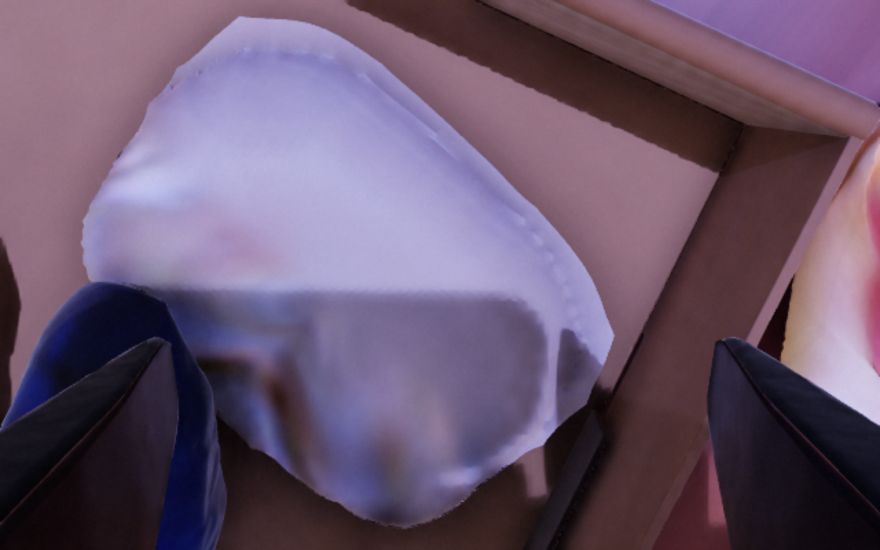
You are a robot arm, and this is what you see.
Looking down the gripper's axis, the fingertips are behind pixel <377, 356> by 2.9 inches.
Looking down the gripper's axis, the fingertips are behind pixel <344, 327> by 2.9 inches.
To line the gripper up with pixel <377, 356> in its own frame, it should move 0.5 inches left and 1.8 inches down.
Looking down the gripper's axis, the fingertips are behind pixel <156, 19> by 4.7 inches.
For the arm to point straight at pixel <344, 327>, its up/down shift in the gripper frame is 1.6 inches down.
